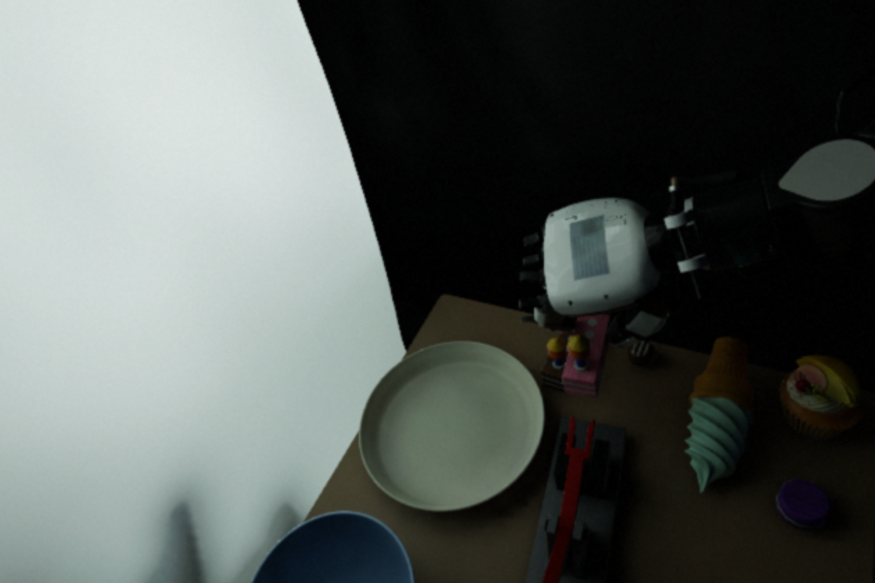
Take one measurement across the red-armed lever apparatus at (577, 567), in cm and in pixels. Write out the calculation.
Real size ≈ 6.5 cm
Endpoints: (530, 561), (606, 572)
Size in the image = √((606 − 530)² + (572 − 561)²) = 77 px
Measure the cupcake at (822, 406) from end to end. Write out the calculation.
Real size ≈ 7.6 cm
Endpoints: (813, 354), (829, 438)
Size in the image = √((829 − 813)² + (438 − 354)²) = 86 px
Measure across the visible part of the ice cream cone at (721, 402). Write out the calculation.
Real size ≈ 14.1 cm
Endpoints: (713, 481), (728, 336)
Size in the image = √((728 − 713)² + (481 − 336)²) = 146 px
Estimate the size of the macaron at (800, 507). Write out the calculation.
Real size ≈ 4.1 cm
Endpoints: (792, 525), (814, 482)
Size in the image = √((814 − 792)² + (525 − 482)²) = 48 px
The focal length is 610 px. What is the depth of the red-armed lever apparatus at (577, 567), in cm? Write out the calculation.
Distance = focal length × real size / size in the image = 610 × 6.5 / 77 = 51.5 cm
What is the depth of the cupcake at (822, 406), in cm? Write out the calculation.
Distance = focal length × real size / size in the image = 610 × 7.6 / 86 = 53.9 cm
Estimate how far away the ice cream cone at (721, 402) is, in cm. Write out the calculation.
Distance = focal length × real size / size in the image = 610 × 14.1 / 146 = 58.9 cm
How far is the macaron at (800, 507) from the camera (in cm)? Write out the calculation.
Distance = focal length × real size / size in the image = 610 × 4.1 / 48 = 52.1 cm
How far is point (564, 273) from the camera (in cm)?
48.7
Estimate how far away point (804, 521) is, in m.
0.50
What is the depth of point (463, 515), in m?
0.59
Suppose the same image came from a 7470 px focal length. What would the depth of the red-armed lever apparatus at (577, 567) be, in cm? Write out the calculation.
Distance = focal length × real size / size in the image = 7470 × 6.5 / 77 = 630.6 cm
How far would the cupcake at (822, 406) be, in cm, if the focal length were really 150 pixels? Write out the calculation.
Distance = focal length × real size / size in the image = 150 × 7.6 / 86 = 13.3 cm
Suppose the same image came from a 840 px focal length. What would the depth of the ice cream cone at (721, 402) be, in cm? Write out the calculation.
Distance = focal length × real size / size in the image = 840 × 14.1 / 146 = 81.1 cm
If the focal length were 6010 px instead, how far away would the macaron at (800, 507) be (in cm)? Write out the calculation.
Distance = focal length × real size / size in the image = 6010 × 4.1 / 48 = 513.4 cm
